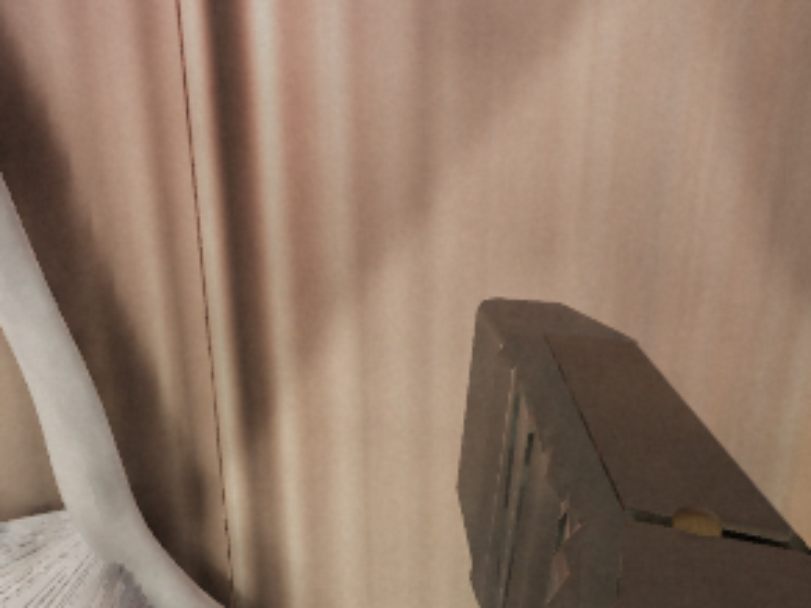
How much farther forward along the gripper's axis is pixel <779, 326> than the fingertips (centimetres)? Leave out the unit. 10.0
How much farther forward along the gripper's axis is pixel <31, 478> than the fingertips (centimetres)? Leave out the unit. 9.9
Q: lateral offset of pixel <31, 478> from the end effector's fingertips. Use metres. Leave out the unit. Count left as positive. 0.035
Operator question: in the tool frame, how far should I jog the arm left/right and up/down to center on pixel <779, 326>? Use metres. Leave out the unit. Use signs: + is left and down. -0.116, 0.058
